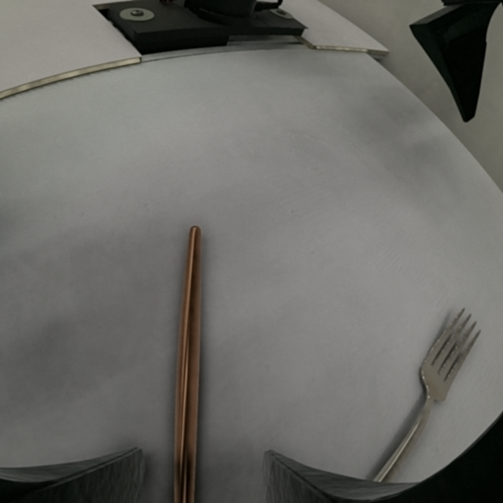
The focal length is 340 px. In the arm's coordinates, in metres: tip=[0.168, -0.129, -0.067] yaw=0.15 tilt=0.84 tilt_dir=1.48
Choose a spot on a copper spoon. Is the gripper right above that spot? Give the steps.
Copper spoon: pixel (191, 336)
Where the gripper would land: (194, 444)
Gap right in the image: about -0.002 m
Gap up in the image: about 0.043 m
Image right, in the arm's axes = (cos(yaw), sin(yaw)) = (cos(0.15), sin(0.15)) = (0.989, 0.149)
Image up, in the arm's axes = (-sin(yaw), cos(yaw)) = (-0.149, 0.989)
Move = gap right * image right + gap up * image up = -0.002 * (0.989, 0.149) + 0.043 * (-0.149, 0.989) = (-0.008, 0.042) m
Target = tip + move = (0.168, -0.129) + (-0.008, 0.042) = (0.160, -0.087) m
Length of the move = sqrt((-0.008)^2 + 0.042^2) = 0.043 m
Lined up (within 0.02 m)? 0.043 >= 0.02, so no
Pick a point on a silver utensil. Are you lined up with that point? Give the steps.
Silver utensil: pixel (440, 388)
Where the gripper would land: (194, 444)
Gap right in the image: about 0.144 m
Gap up in the image: about 0.014 m
Image right, in the arm's axes = (cos(yaw), sin(yaw)) = (cos(0.15), sin(0.15)) = (0.989, 0.149)
Image up, in the arm's axes = (-sin(yaw), cos(yaw)) = (-0.149, 0.989)
Move = gap right * image right + gap up * image up = 0.144 * (0.989, 0.149) + 0.014 * (-0.149, 0.989) = (0.140, 0.035) m
Target = tip + move = (0.168, -0.129) + (0.140, 0.035) = (0.308, -0.094) m
Length of the move = sqrt(0.140^2 + 0.035^2) = 0.144 m
Lined up (within 0.02 m)? 0.144 >= 0.02, so no
